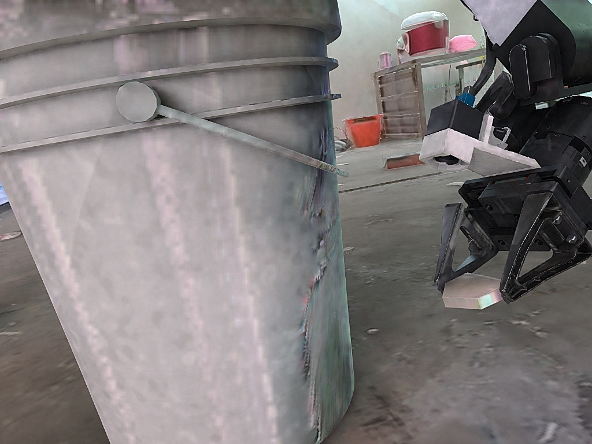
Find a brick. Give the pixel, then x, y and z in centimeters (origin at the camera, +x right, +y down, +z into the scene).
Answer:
(407, 159), at (44.7, -25.1, 174.9)

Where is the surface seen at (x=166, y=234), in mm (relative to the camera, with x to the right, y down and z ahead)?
(-84, 8, 285)

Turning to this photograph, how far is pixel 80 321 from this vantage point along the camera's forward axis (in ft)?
1.065

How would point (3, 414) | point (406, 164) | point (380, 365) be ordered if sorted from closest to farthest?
point (380, 365) < point (3, 414) < point (406, 164)

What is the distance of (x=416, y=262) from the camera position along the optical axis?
0.750m

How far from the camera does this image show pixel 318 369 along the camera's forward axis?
365mm

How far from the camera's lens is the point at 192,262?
0.962ft

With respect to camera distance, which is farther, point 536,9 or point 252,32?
point 536,9

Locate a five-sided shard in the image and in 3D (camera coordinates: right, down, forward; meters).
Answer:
(471, 288), at (0.134, 0.051, 0.335)

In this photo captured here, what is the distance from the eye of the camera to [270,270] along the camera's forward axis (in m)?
0.317

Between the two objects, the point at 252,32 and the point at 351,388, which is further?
the point at 351,388

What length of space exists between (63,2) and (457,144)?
265mm

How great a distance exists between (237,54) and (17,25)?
120 mm

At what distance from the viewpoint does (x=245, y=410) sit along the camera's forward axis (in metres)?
0.334

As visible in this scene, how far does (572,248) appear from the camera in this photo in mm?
318

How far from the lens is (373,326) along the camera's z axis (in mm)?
563

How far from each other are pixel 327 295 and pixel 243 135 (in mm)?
162

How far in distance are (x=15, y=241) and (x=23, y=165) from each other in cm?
159.4

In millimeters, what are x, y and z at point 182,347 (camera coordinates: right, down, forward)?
(-80, 89, 310)
